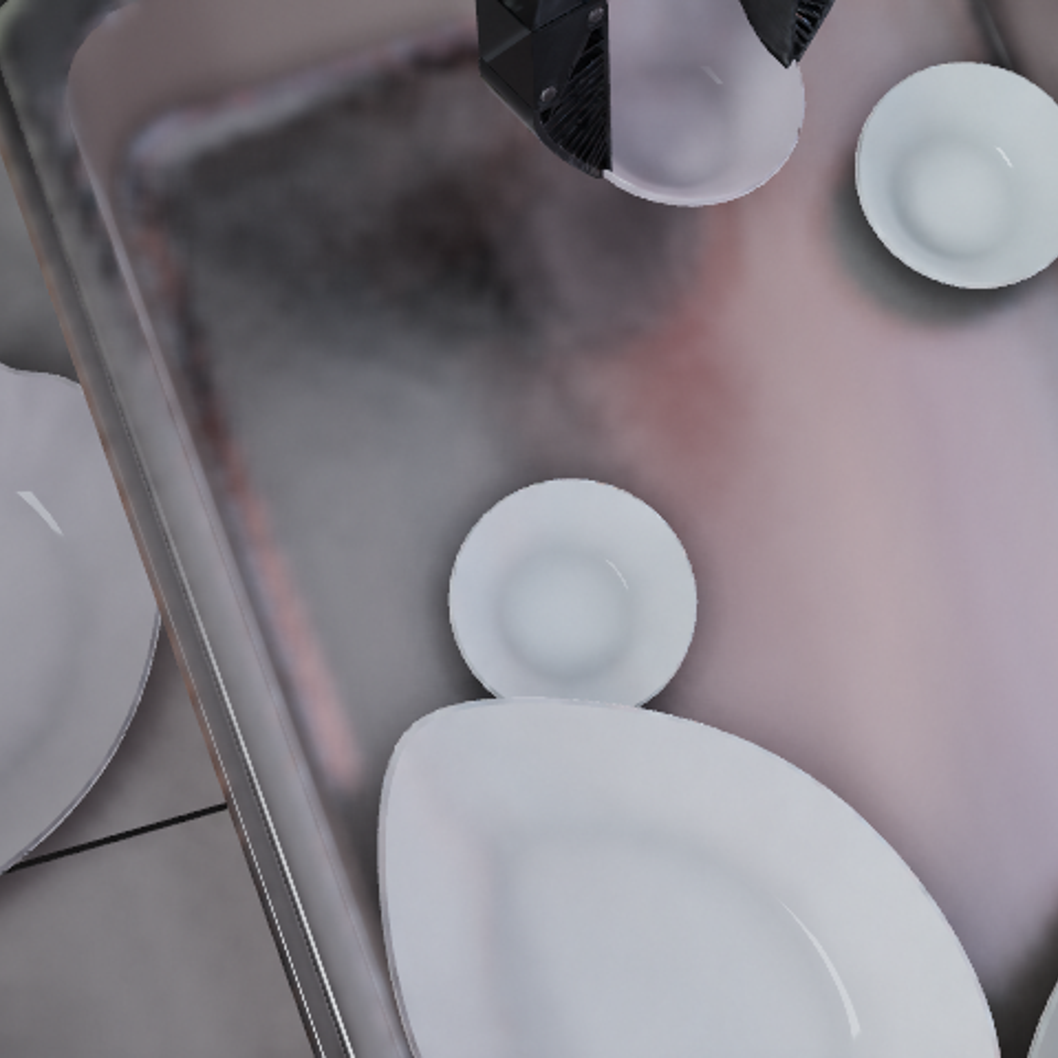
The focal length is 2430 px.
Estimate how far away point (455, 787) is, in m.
0.682
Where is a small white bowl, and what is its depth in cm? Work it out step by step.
Pixel: (955, 190)
Endpoints: (888, 91), (1055, 258)
Size in pixels = √((1055 - 888)² + (258 - 91)²) = 236 px
Real size ≈ 7.1 cm
Depth = focal length × real size / size in pixels = 2430 × 7.1 / 236 = 73.1 cm
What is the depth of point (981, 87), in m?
0.739
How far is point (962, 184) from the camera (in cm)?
74.7
